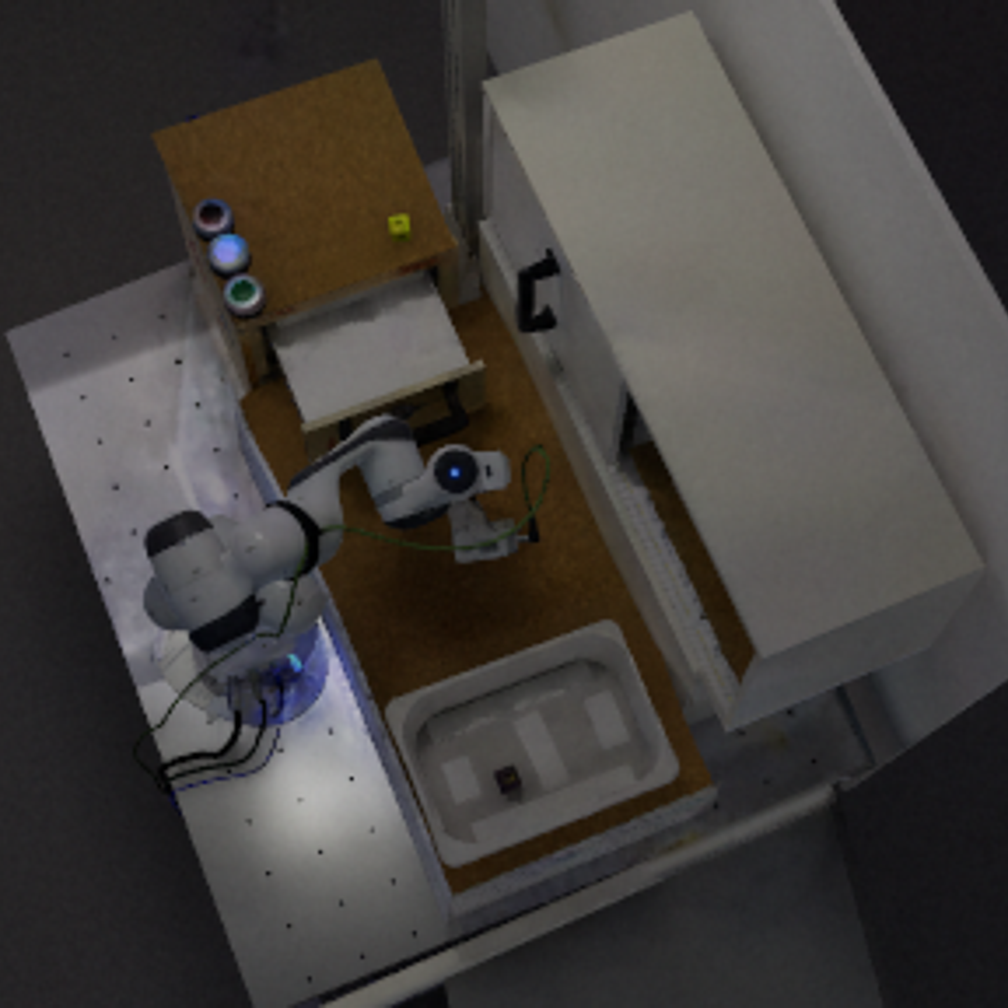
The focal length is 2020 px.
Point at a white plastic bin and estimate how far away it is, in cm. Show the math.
Location: (516, 705)
Edge pixels: (415, 787), (647, 694)
Size in the image = √((647 − 415)² + (787 − 694)²) = 250 px
Physical size ≈ 41.3 cm
Distance = focal length × physical size ÷ size in the image = 2020 × 41.3 ÷ 250 = 333.7 cm
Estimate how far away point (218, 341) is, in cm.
384.6
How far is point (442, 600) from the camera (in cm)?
347.1
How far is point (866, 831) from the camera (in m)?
4.378
